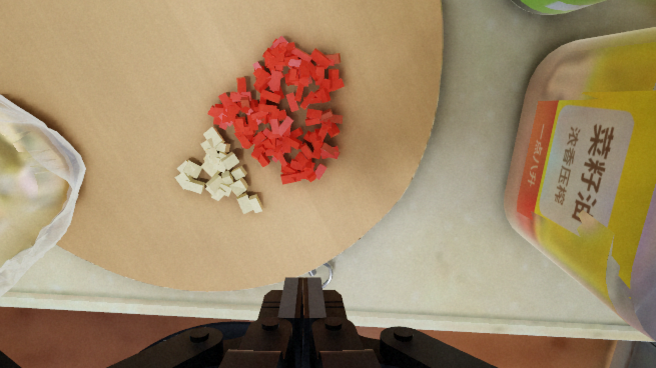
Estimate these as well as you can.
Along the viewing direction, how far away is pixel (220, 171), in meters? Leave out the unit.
0.268
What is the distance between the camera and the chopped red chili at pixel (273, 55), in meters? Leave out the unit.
0.253
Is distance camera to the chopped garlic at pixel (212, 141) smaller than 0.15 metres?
No.
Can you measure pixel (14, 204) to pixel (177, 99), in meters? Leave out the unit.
0.117
